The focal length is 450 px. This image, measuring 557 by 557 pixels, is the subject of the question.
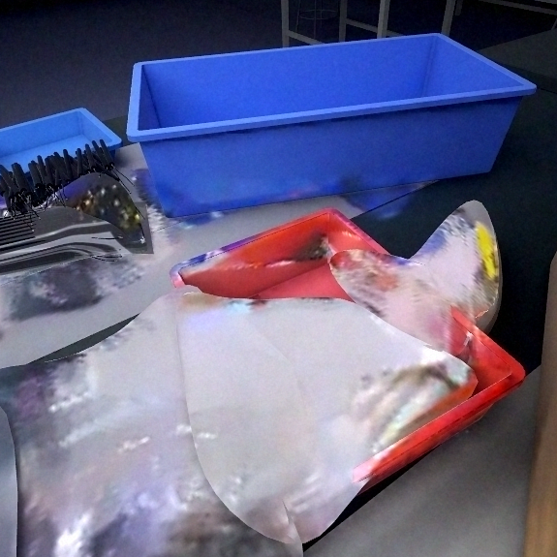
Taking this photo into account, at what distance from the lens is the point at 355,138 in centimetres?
67.6

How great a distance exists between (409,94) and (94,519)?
93.7cm

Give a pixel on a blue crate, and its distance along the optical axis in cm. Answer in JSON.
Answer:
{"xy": [277, 96], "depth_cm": 90.1}

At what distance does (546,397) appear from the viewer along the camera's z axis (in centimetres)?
40.7

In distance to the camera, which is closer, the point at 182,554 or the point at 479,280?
the point at 182,554

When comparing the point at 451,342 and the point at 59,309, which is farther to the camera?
the point at 59,309

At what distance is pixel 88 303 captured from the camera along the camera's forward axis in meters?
0.576

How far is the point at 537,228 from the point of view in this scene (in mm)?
664

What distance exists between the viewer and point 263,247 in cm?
54.2

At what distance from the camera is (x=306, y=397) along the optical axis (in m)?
0.361

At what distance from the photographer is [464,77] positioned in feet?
2.682

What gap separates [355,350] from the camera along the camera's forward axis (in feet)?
1.281

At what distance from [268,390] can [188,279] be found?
0.200m

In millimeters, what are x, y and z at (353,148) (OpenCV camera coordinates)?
(113, -197, 688)

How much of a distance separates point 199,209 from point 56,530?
0.490m

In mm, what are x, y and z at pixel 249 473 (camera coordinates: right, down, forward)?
(-20, 135, 314)

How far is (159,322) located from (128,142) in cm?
61.5

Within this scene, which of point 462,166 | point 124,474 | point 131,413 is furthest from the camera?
point 462,166
